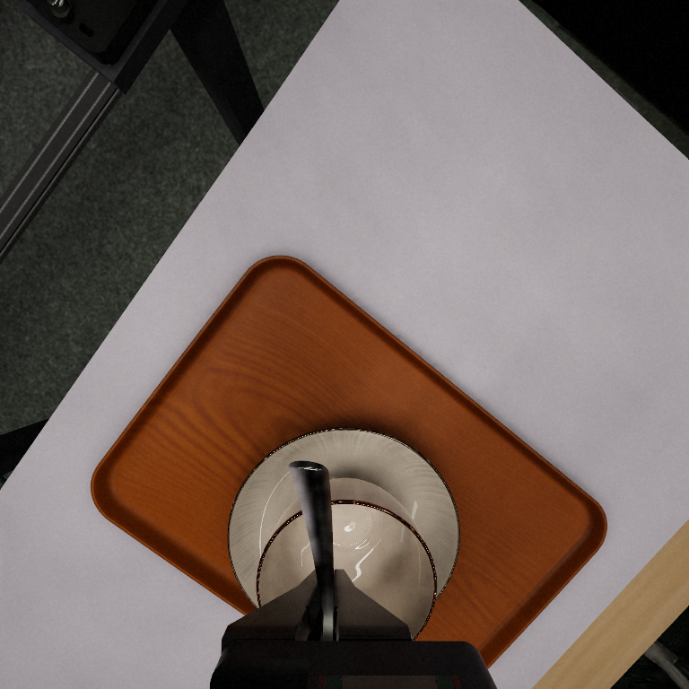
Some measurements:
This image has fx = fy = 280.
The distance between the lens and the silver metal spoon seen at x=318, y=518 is 3.3 inches.
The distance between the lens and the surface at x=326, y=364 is 9.3 inches.
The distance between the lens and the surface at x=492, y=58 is 8.5 inches.
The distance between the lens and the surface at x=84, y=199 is 32.9 inches.
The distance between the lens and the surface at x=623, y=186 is 8.9 inches.
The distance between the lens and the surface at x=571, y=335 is 9.4 inches.
